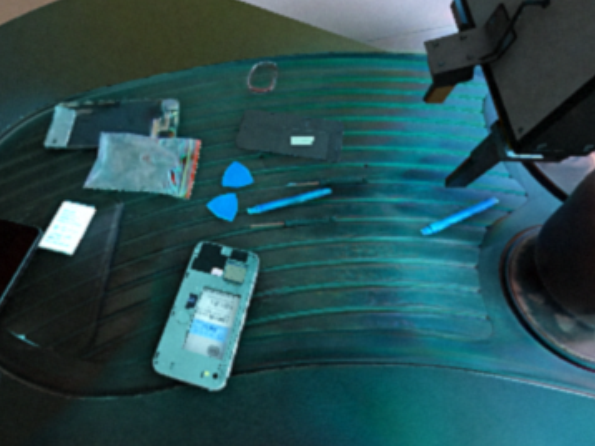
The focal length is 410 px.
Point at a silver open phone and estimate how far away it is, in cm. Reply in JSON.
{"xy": [221, 308], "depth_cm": 33.9}
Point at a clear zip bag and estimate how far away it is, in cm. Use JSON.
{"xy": [165, 160], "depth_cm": 42.4}
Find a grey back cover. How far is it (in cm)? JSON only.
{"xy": [276, 133], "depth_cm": 44.5}
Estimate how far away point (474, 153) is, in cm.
28.0
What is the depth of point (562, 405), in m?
0.30
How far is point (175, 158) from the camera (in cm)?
42.6
